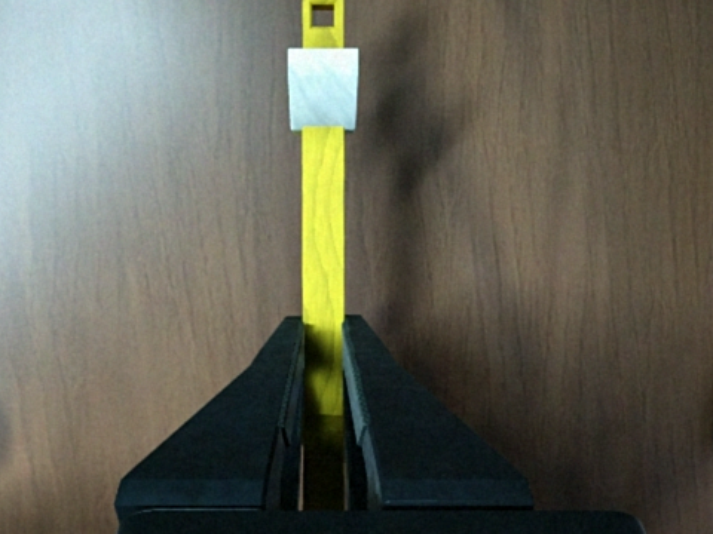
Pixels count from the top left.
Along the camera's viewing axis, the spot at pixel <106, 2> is 196 millimeters out.
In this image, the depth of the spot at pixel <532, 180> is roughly 216 millimeters.
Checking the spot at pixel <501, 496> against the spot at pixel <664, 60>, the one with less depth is the spot at pixel <501, 496>.
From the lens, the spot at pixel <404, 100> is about 209 millimeters away.
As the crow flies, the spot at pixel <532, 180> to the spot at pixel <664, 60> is 59 millimeters.
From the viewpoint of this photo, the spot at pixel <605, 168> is 219 millimeters away.
